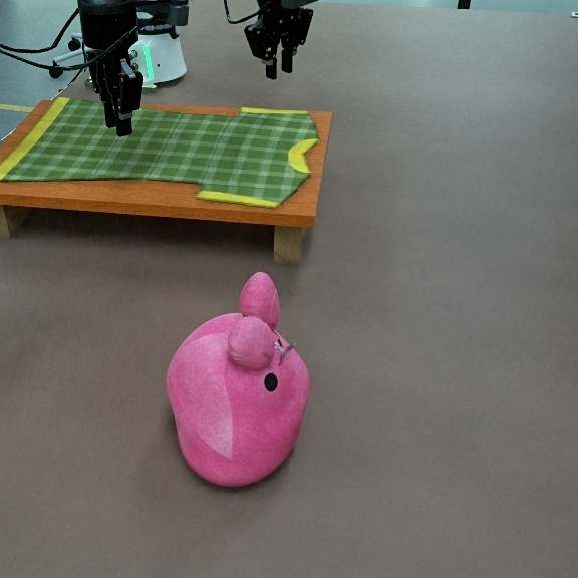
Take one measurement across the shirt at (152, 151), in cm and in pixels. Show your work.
Real size ≈ 49.2 cm
Opposite edges: (18, 144), (305, 160)
Apparent size = √((305 − 18)² + (160 − 144)²) = 287 px
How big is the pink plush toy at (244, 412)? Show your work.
Real size ≈ 17.6 cm
Opposite edges: (209, 320), (268, 474)
Apparent size = √((268 − 209)² + (474 − 320)²) = 165 px
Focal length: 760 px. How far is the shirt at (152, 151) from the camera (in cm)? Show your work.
Depth = focal length × real size ÷ apparent size = 760 × 49.2 ÷ 287 = 130.3 cm
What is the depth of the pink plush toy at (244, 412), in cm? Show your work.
Depth = focal length × real size ÷ apparent size = 760 × 17.6 ÷ 165 = 81.1 cm
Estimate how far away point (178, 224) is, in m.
1.28
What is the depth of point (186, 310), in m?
1.09
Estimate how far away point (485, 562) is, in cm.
74.5
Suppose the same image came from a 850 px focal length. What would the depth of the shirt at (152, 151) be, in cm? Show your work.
Depth = focal length × real size ÷ apparent size = 850 × 49.2 ÷ 287 = 145.7 cm
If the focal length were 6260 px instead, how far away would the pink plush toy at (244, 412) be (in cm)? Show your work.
Depth = focal length × real size ÷ apparent size = 6260 × 17.6 ÷ 165 = 667.7 cm
